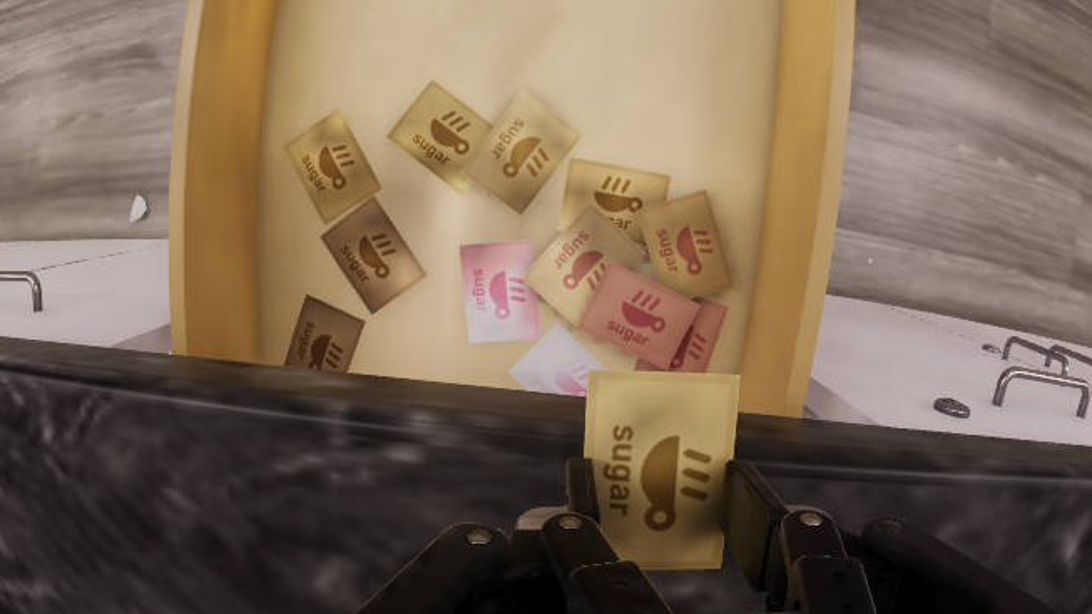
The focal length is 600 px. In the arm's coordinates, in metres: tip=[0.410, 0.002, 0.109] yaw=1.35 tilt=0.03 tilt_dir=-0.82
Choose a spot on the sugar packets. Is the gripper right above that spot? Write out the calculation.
Sugar packets: pixel (683, 240)
Where the gripper would land: (639, 430)
Gap right in the picture ≈ 0.038 m
Gap up in the picture ≈ 0.062 m
Picture right, in the arm's axes = (cos(yaw), sin(yaw)) = (cos(1.35), sin(1.35)) = (0.219, 0.976)
Picture up, in the arm's axes = (-sin(yaw), cos(yaw)) = (-0.976, 0.219)
Move = gap right × picture right + gap up × picture up = 0.038 × (0.219, 0.976) + 0.062 × (-0.976, 0.219) = (-0.052, 0.051) m
New position = tip + move = (0.410, 0.002) + (-0.052, 0.051) = (0.358, 0.053) m
Distance to move = √((-0.052)² + 0.051²) = 0.073 m
Lined up (within 0.02 m)? 0.073 ≥ 0.02, so no
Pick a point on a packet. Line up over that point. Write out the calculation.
Packet: pixel (646, 186)
Where the gripper would land: (639, 430)
Gap right in the picture ≈ 0.016 m
Gap up in the picture ≈ 0.092 m
Picture right, in the arm's axes = (cos(yaw), sin(yaw)) = (cos(1.35), sin(1.35)) = (0.219, 0.976)
Picture up, in the arm's axes = (-sin(yaw), cos(yaw)) = (-0.976, 0.219)
Move = gap right × picture right + gap up × picture up = 0.016 × (0.219, 0.976) + 0.092 × (-0.976, 0.219) = (-0.086, 0.036) m
New position = tip + move = (0.410, 0.002) + (-0.086, 0.036) = (0.324, 0.038) m
Distance to move = √((-0.086)² + 0.036²) = 0.093 m
Lined up before the move (within 0.02 m)? 0.093 ≥ 0.02, so no
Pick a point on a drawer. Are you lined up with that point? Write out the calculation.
Drawer: pixel (674, 34)
Where the gripper would land: (639, 430)
Gap right in the picture ≈ 0.030 m
Gap up in the picture ≈ 0.185 m
Picture right, in the arm's axes = (cos(yaw), sin(yaw)) = (cos(1.35), sin(1.35)) = (0.219, 0.976)
Picture up, in the arm's axes = (-sin(yaw), cos(yaw)) = (-0.976, 0.219)
Move = gap right × picture right + gap up × picture up = 0.030 × (0.219, 0.976) + 0.185 × (-0.976, 0.219) = (-0.174, 0.070) m
New position = tip + move = (0.410, 0.002) + (-0.174, 0.070) = (0.236, 0.072) m
Distance to move = √((-0.174)² + 0.070²) = 0.188 m
Lined up (within 0.02 m)? 0.188 ≥ 0.02, so no
